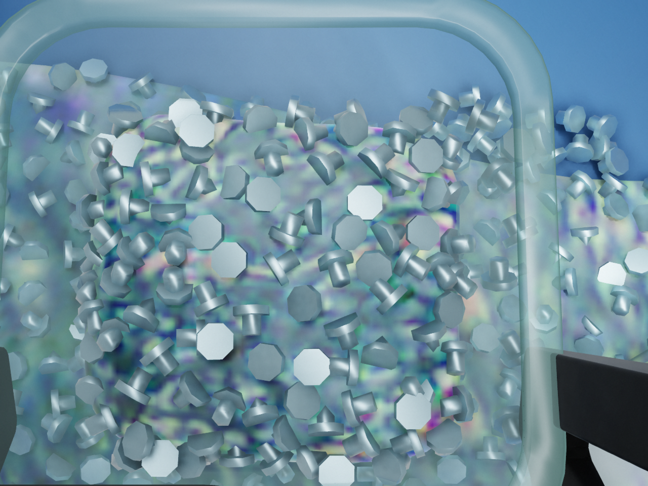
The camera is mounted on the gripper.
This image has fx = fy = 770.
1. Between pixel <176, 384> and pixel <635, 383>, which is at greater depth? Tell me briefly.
Between pixel <176, 384> and pixel <635, 383>, the more distant from the lens is pixel <176, 384>.
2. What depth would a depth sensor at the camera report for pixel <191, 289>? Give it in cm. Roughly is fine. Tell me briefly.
In camera coordinates, pixel <191, 289> has a depth of 12 cm.
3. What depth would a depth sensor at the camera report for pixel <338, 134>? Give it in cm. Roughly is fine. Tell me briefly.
Looking through the camera, pixel <338, 134> is about 13 cm away.
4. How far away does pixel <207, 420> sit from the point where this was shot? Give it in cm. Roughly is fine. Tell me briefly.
The z-distance from the camera to pixel <207, 420> is 12 cm.
